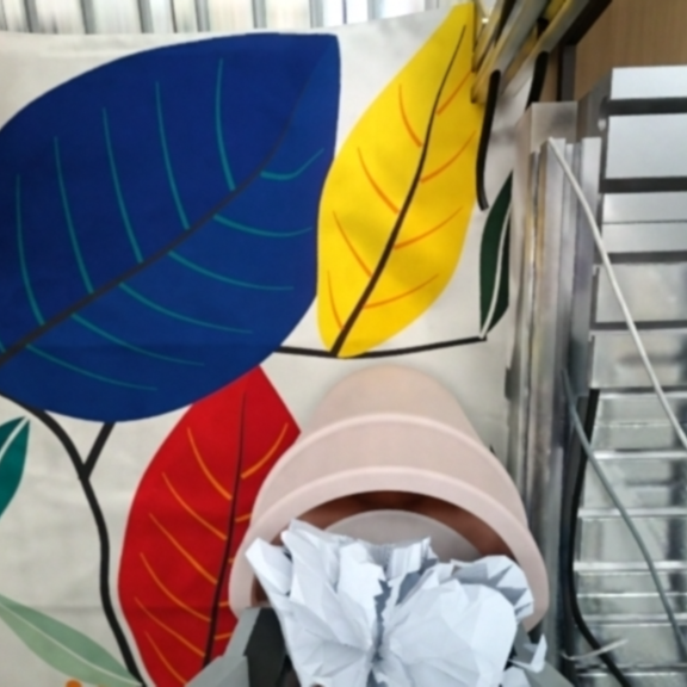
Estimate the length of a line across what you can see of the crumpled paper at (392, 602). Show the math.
Real size ≈ 6.9 cm
Edges: (270, 602), (532, 602)
Size in the image = 532 − 270 = 262 px
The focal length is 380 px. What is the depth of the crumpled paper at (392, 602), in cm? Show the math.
Depth = focal length × real size ÷ size in the image = 380 × 6.9 ÷ 262 = 10.0 cm
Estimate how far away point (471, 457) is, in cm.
16.4
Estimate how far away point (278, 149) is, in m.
0.278
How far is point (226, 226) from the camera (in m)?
0.288
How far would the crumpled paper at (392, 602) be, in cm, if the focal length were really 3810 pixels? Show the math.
Depth = focal length × real size ÷ size in the image = 3810 × 6.9 ÷ 262 = 100.3 cm
